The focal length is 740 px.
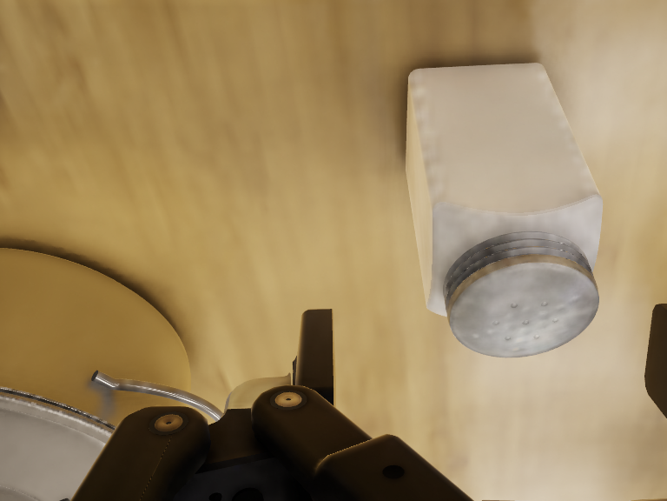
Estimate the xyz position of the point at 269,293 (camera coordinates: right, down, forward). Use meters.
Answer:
(-0.021, 0.014, 0.246)

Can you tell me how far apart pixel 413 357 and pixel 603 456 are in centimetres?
11.4

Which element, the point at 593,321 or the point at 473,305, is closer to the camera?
the point at 473,305

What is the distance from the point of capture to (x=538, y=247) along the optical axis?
14.5 centimetres

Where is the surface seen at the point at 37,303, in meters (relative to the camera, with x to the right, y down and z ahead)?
(-0.084, 0.015, 0.211)

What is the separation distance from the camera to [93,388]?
0.672ft

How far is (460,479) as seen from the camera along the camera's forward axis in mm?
335

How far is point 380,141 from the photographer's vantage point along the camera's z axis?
20.4cm

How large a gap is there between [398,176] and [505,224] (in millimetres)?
68

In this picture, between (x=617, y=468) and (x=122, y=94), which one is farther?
(x=617, y=468)

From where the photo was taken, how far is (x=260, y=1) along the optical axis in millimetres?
176

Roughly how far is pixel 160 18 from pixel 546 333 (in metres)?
0.115

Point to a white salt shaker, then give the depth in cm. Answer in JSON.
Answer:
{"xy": [470, 182], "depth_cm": 15.6}

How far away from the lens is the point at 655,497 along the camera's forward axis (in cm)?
35.0

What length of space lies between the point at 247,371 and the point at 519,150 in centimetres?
15.1

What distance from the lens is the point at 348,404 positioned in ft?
0.959

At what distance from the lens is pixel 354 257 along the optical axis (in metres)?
0.235
